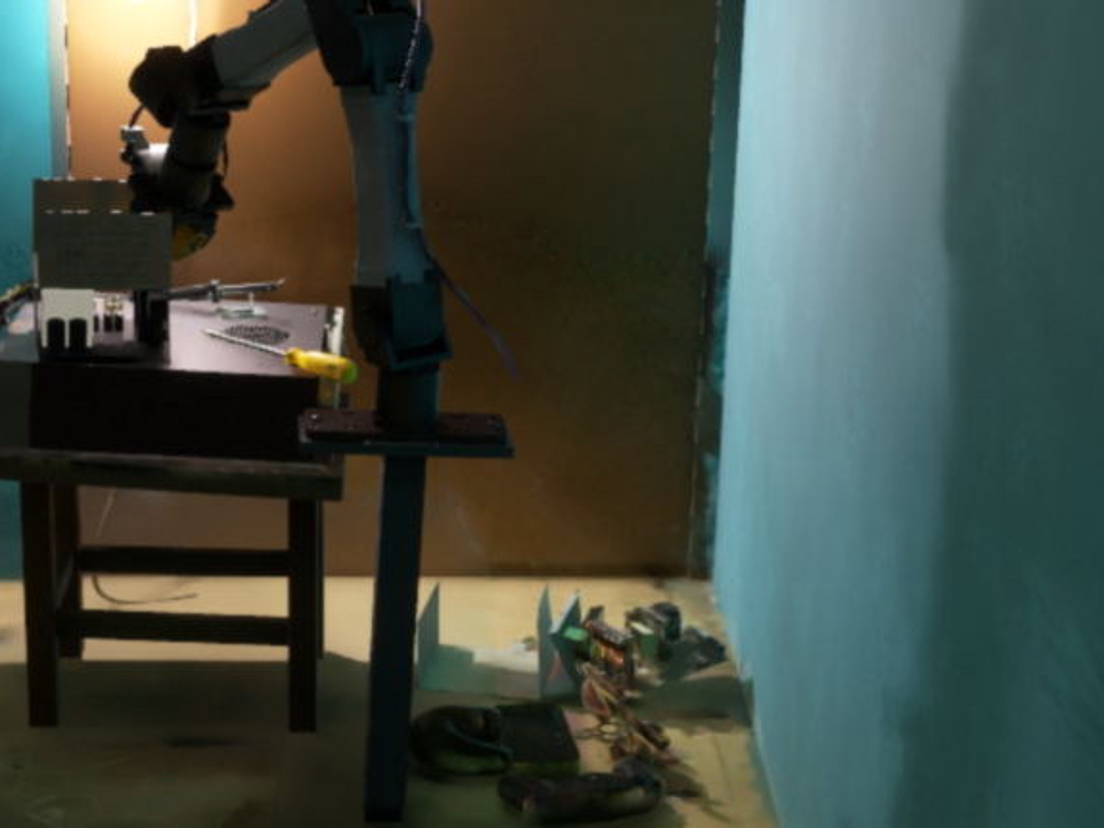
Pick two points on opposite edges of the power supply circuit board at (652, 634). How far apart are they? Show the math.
Real span ~ 9.8 cm
Endpoints: (643, 605), (667, 683)
Span in pixels = sqrt((667 - 643)**2 + (683 - 605)**2) = 82 px
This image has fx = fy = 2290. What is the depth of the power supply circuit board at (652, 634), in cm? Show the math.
Depth = focal length * real span / span in pixels = 2290 * 9.8 / 82 = 273.7 cm
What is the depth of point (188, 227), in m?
2.502
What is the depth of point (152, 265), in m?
2.437
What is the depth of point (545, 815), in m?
2.386
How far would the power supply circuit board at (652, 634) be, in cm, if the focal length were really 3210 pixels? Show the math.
Depth = focal length * real span / span in pixels = 3210 * 9.8 / 82 = 383.6 cm
